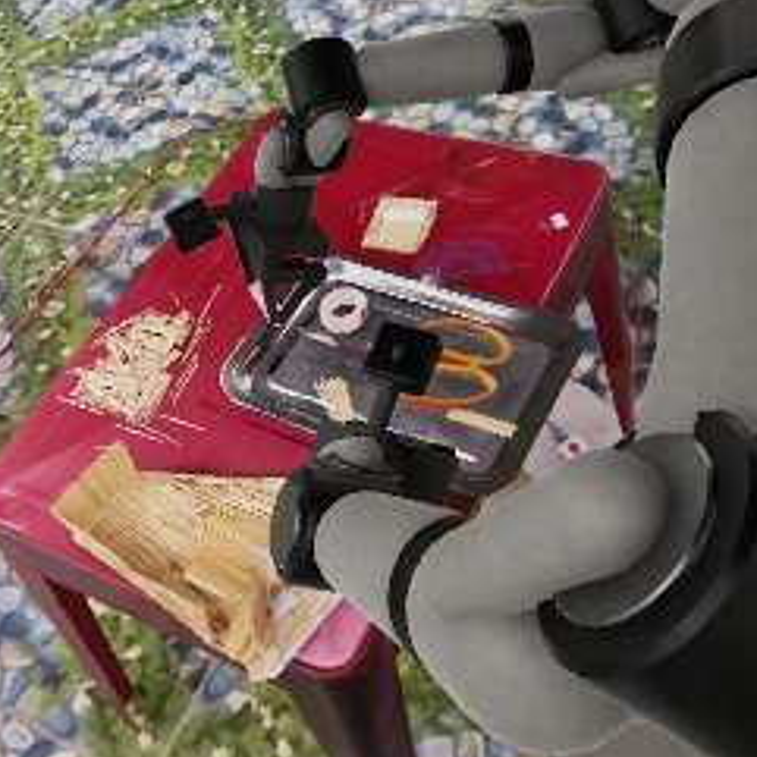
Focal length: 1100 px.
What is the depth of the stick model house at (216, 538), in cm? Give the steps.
True size ≈ 24.8 cm
Edge pixels: (107, 451), (320, 622)
Size in pixels = sqrt((320 - 107)^2 + (622 - 451)^2) = 273 px
Distance from the camera = focal length * true size / size in pixels = 1100 * 24.8 / 273 = 99.9 cm
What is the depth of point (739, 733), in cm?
29.4
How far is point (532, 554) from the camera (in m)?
0.32
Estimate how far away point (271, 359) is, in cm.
111.9
